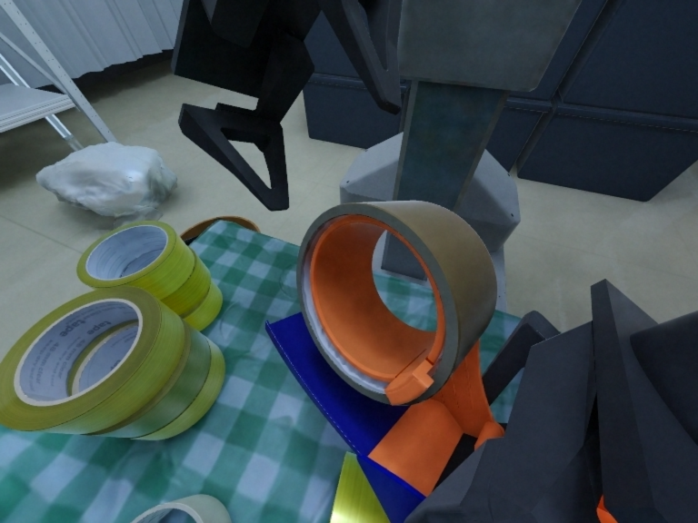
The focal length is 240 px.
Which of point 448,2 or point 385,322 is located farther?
point 448,2

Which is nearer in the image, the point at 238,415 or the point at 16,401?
the point at 16,401

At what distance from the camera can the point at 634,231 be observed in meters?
1.05

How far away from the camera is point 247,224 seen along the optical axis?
75.6cm

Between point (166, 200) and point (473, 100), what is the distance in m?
1.39

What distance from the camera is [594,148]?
42.56 inches

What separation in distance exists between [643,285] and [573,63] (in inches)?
36.76

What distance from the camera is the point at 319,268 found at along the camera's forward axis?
0.13 meters

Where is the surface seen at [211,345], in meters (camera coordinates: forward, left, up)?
(0.286, 0.162, -0.099)

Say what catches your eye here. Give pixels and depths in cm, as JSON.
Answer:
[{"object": "thick tape roll", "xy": [21, 377], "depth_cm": 18.4}]

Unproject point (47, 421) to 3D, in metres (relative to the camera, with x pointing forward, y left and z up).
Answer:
(0.165, 0.204, -0.109)

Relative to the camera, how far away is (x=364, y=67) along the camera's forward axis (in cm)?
9.2

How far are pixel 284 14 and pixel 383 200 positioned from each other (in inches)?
21.14

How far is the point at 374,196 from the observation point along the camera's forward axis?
2.174 ft

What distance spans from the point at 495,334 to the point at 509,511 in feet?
1.07

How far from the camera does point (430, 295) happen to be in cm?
36.1

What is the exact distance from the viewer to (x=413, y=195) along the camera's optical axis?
1.462 ft

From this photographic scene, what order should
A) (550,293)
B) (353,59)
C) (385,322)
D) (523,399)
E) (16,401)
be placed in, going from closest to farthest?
1. (523,399)
2. (353,59)
3. (385,322)
4. (16,401)
5. (550,293)
